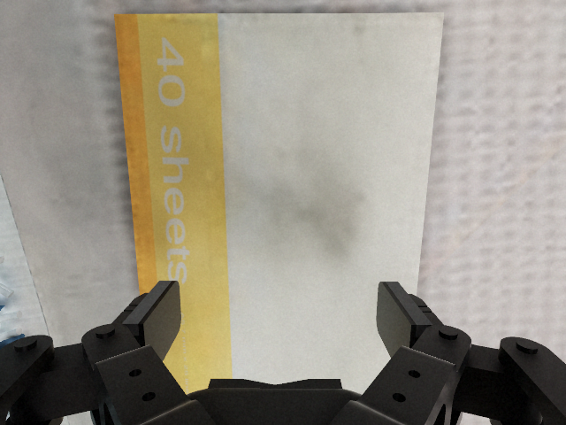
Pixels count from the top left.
<question>From the spot at pixel (185, 1), how far is the spot at pixel (309, 301), in cm? Round it. Don't use digits.</question>
<answer>sixteen centimetres</answer>
<question>Quick one: depth of the spot at pixel (105, 332), in cm? Round it. Don't use digits.</question>
<answer>ten centimetres</answer>
<question>depth of the spot at pixel (346, 176)
I need it in cm. Round it. Don't use digits.</question>
<answer>seventeen centimetres</answer>
